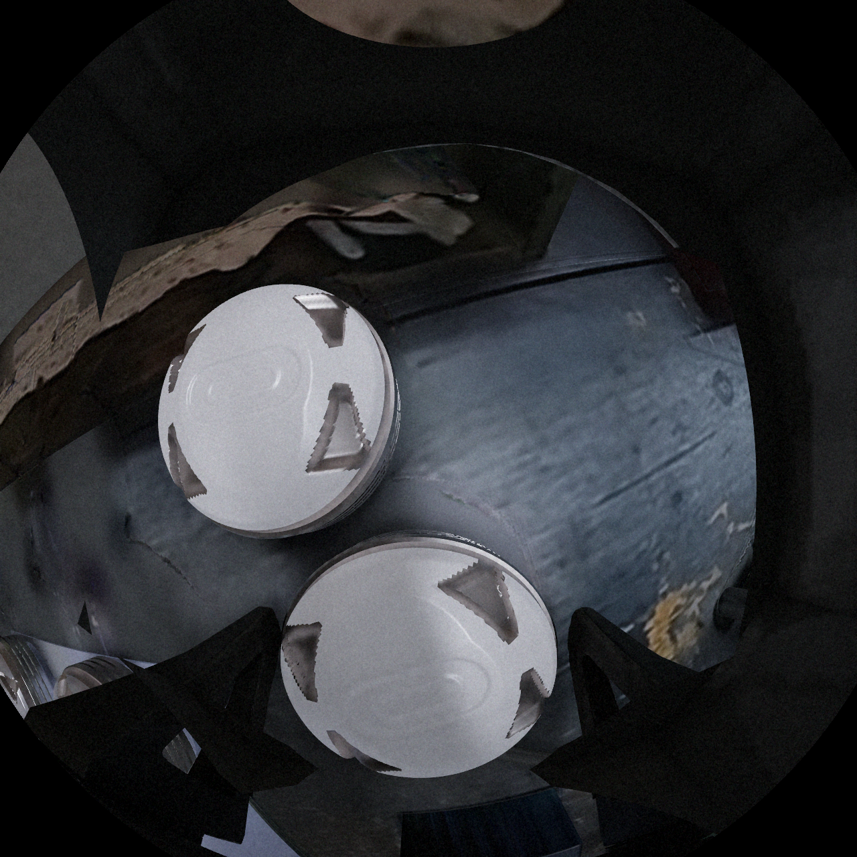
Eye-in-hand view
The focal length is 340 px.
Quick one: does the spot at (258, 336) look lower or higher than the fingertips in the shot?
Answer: The spot at (258, 336) is higher in the shot.
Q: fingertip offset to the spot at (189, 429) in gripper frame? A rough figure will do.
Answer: Left by 6 centimeters, up by 6 centimeters, forward by 1 centimeter.
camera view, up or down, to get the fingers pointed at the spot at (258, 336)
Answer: Up.
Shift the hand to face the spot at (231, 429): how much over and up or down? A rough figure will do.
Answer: Left by 5 centimeters, up by 6 centimeters.
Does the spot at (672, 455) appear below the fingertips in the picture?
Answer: No.
